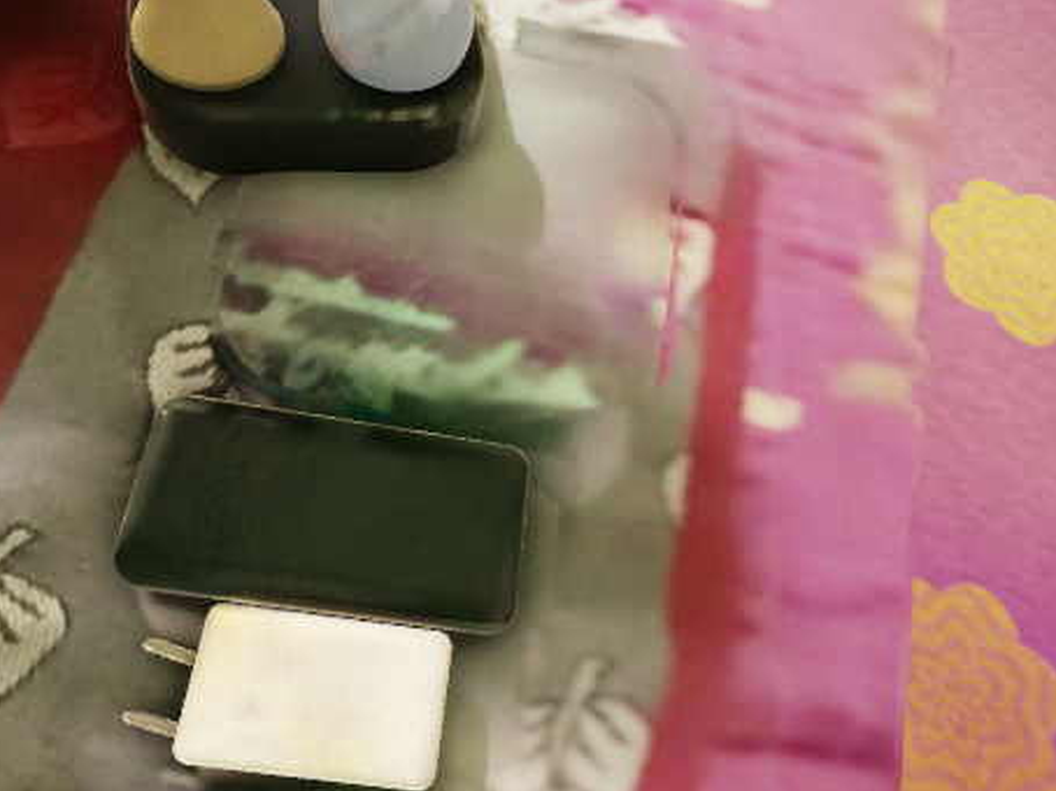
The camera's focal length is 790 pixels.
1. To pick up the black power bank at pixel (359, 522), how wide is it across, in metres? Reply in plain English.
The black power bank at pixel (359, 522) is approximately 0.064 m in width.
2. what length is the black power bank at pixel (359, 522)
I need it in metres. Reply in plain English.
At full length, the black power bank at pixel (359, 522) measures close to 0.126 m.
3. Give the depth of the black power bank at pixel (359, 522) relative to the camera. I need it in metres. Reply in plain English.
From the viewpoint of this photo, the black power bank at pixel (359, 522) is 0.258 m away.
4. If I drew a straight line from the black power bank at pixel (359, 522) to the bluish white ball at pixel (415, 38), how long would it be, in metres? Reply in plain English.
The black power bank at pixel (359, 522) and the bluish white ball at pixel (415, 38) sit about 0.176 m from each other.
